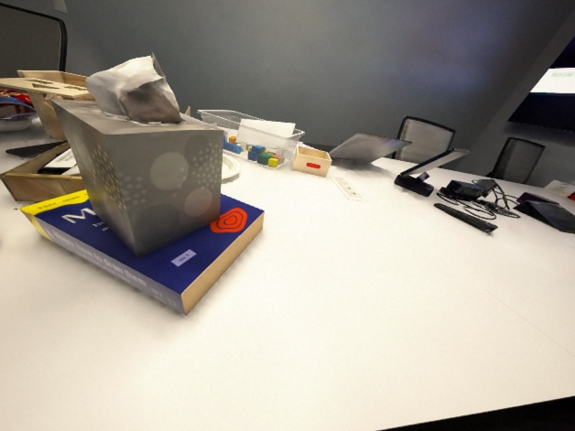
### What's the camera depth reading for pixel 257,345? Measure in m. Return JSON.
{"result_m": 0.197}

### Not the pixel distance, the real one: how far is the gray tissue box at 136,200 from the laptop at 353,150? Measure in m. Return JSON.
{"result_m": 0.852}

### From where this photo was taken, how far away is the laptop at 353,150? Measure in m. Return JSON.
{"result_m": 0.839}

